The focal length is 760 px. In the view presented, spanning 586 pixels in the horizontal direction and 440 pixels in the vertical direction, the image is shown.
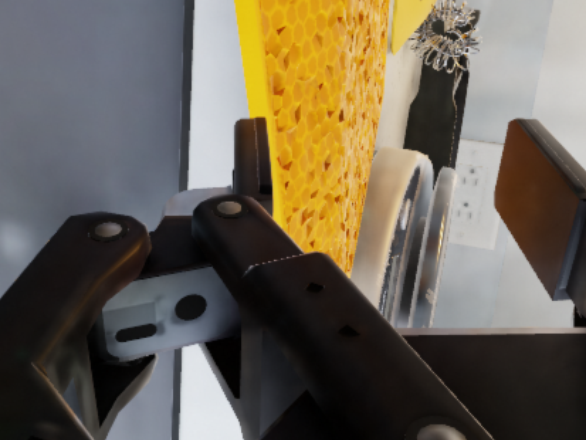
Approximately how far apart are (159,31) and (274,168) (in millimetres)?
84

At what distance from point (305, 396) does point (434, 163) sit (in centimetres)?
46.2

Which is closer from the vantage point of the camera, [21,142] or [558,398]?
[558,398]

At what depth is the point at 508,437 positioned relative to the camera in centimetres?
8.3

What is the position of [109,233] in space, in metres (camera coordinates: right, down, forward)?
(-0.027, 0.002, 0.112)

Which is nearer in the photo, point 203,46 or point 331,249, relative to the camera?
point 203,46

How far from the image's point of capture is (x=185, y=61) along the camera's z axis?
25.7cm

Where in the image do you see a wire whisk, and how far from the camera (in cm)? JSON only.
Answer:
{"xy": [430, 39], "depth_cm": 44.0}

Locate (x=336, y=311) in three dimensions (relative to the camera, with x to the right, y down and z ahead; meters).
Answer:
(0.005, 0.011, 0.091)

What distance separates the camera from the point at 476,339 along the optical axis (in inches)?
3.90

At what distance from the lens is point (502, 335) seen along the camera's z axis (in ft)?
0.329

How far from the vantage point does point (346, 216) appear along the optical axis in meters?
0.276

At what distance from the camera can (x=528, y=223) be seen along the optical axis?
0.154 m

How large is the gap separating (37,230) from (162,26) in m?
0.097

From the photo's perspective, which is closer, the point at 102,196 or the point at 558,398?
the point at 558,398

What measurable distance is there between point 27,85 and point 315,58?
121 millimetres

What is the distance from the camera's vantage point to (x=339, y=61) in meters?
0.228

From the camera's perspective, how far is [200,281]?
0.384ft
